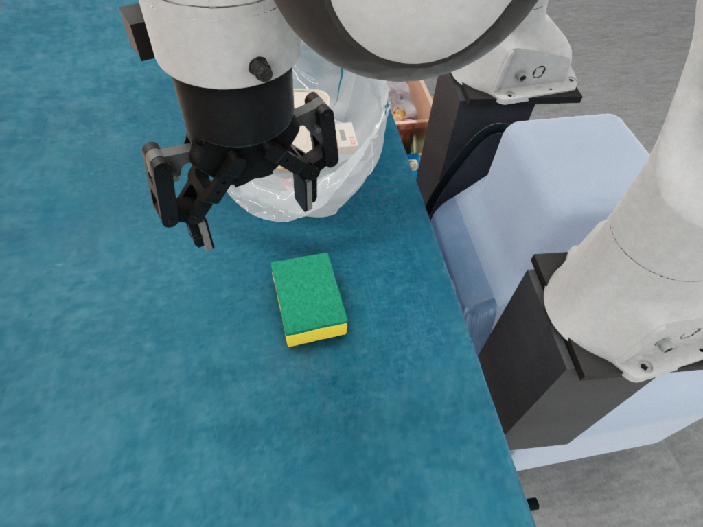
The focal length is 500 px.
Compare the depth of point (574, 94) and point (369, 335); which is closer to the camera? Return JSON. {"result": "point (369, 335)"}
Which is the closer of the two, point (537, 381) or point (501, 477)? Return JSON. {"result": "point (501, 477)"}
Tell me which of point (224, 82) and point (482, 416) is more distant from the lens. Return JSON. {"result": "point (482, 416)"}
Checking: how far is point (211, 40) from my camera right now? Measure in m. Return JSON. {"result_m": 0.254}
